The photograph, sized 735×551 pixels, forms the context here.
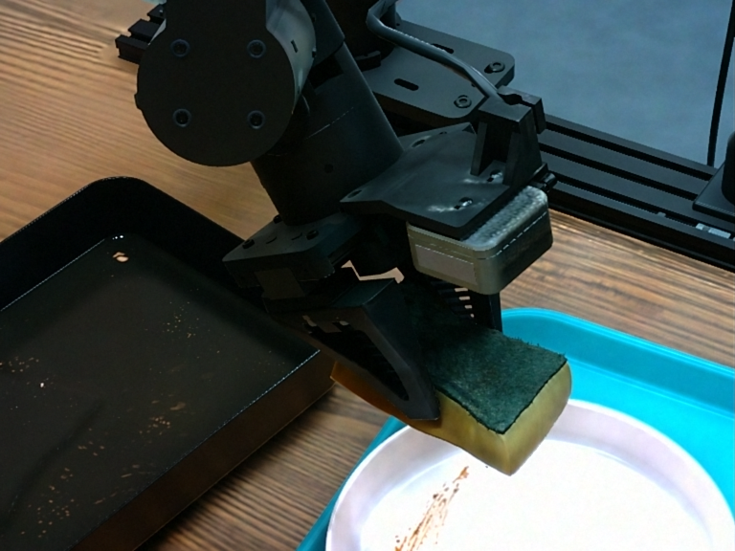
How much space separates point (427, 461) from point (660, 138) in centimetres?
142.8

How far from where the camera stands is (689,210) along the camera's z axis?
38.30 inches

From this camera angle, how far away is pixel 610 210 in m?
0.979

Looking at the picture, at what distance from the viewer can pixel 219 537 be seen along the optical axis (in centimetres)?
83.7

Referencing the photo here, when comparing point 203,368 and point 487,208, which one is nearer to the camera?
point 487,208

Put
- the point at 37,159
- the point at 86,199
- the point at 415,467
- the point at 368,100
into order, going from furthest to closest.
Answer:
the point at 37,159 → the point at 86,199 → the point at 415,467 → the point at 368,100

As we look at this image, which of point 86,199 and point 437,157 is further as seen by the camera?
point 86,199

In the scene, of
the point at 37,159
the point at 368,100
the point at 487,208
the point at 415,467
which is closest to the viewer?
the point at 487,208

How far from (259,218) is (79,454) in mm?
200

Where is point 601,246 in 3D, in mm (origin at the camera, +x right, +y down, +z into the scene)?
(129, -16, 978)

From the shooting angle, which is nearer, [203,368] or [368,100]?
[368,100]

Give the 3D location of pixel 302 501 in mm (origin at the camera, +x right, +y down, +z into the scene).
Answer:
(-31, 109, 851)

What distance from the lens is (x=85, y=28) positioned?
1155 millimetres

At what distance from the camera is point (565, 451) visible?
85.8 centimetres

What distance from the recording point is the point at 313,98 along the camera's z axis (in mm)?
693

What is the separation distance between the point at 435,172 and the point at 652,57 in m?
1.720

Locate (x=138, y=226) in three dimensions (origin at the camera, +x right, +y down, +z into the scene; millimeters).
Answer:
(-127, -27, 981)

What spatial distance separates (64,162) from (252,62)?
0.458m

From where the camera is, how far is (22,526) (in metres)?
0.836

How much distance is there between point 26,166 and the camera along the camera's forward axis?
1.050 metres

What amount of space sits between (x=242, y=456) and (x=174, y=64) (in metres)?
0.294

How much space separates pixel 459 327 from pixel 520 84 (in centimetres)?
158.3

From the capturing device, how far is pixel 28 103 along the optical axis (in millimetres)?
1096
